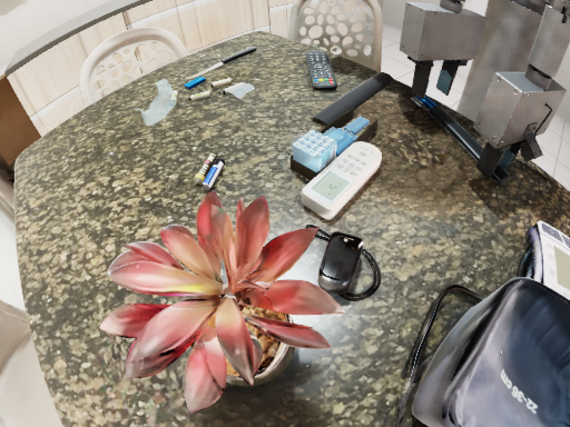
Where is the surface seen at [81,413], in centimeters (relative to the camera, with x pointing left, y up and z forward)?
(20.9, -20.6, 19.9)

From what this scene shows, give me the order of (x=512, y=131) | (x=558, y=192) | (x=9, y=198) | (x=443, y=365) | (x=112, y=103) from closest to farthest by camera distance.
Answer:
(x=443, y=365) → (x=512, y=131) → (x=558, y=192) → (x=112, y=103) → (x=9, y=198)

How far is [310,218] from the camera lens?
33.4 cm

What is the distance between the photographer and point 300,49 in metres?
0.64

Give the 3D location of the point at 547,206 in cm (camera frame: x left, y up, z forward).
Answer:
(-40.6, 1.1, 32.4)

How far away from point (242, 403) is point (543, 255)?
34.8 centimetres

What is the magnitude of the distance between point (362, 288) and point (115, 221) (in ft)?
1.04

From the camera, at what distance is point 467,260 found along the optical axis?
287 millimetres

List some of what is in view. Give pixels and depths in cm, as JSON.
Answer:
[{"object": "black remote back cover", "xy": [369, 88], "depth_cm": 49.0}, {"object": "white air conditioner remote", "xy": [341, 191], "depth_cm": 32.7}, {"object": "red potted plant", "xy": [233, 320], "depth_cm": 12.5}]

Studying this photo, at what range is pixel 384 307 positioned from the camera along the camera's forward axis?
265 mm

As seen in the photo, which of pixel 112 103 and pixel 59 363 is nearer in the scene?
pixel 59 363

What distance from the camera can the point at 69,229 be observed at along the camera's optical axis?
341 millimetres

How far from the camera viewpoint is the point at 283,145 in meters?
0.41

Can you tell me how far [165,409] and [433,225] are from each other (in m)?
0.35

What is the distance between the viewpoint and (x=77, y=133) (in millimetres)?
492

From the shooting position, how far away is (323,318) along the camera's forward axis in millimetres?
263

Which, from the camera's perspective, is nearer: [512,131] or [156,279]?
[156,279]

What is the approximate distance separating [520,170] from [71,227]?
2.307 ft
